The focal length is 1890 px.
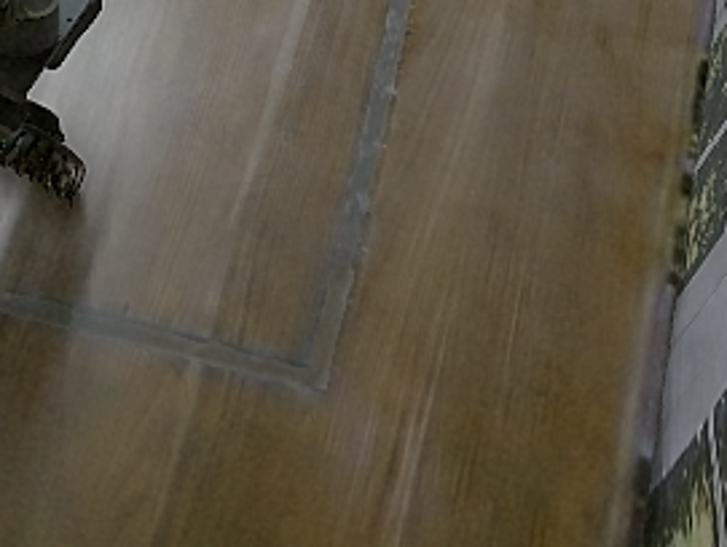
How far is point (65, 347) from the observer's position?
4.668 ft

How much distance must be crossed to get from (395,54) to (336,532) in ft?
1.38

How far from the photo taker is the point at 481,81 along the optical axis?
1.58 metres

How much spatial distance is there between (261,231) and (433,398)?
189 millimetres

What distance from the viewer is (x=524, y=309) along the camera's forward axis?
1.49m

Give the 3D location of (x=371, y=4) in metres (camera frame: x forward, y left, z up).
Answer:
(1.599, -0.007, 0.229)

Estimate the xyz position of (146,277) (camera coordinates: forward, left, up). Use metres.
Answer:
(1.458, 0.168, -0.003)

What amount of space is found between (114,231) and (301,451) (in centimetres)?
23.0

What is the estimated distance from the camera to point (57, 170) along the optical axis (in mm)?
1487

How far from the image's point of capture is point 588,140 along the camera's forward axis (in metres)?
1.57

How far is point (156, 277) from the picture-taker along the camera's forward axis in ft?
4.79

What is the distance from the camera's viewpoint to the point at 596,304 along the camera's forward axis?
1.50 meters

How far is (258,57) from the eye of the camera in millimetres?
1560

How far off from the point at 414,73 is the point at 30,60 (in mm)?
379

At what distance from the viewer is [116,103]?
152.2cm

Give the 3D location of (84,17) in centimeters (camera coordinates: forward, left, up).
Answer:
(135.8, 20.2, 18.6)
